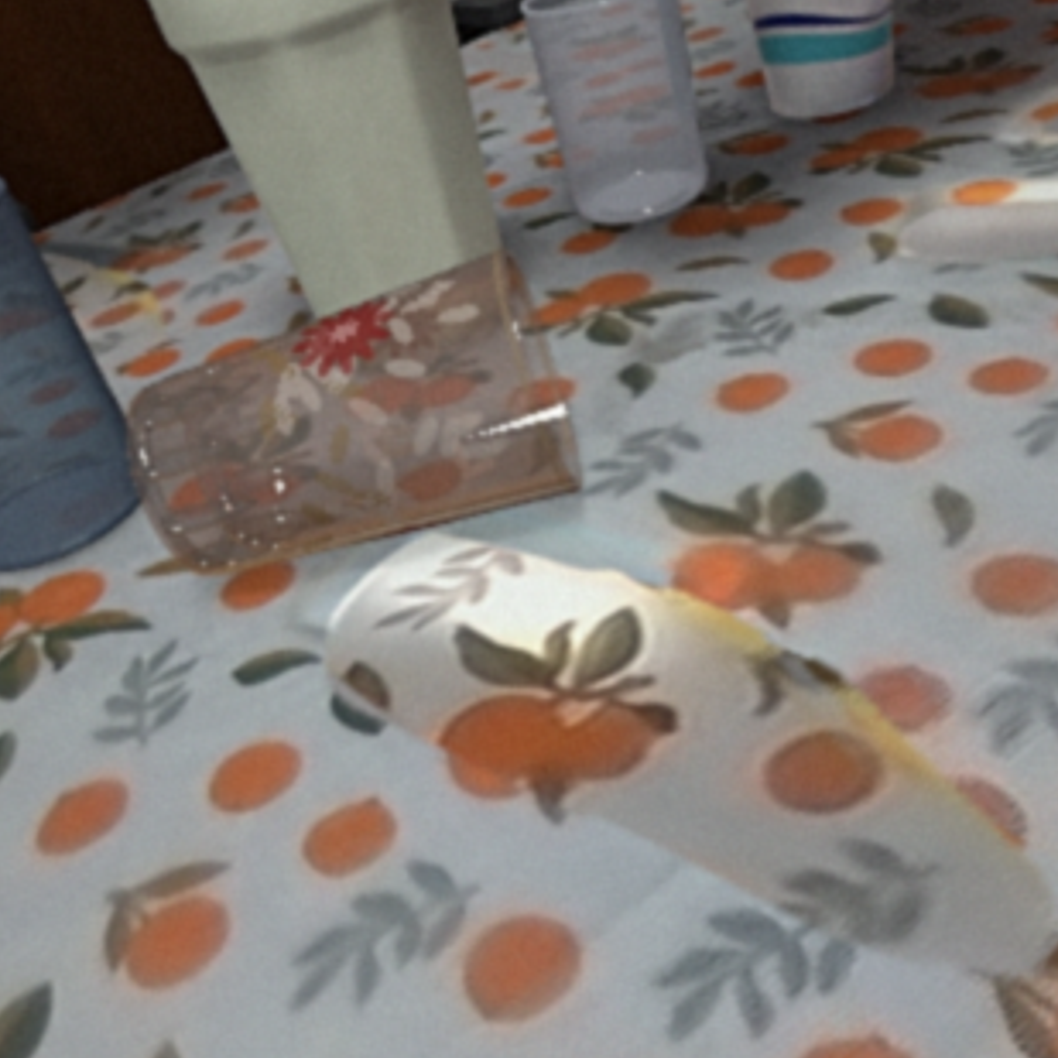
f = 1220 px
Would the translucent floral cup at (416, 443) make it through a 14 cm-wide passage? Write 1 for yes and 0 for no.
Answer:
1
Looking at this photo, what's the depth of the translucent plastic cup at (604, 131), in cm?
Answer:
About 44.7 cm from the camera.
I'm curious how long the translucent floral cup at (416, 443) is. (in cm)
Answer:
11.9 cm, roughly.
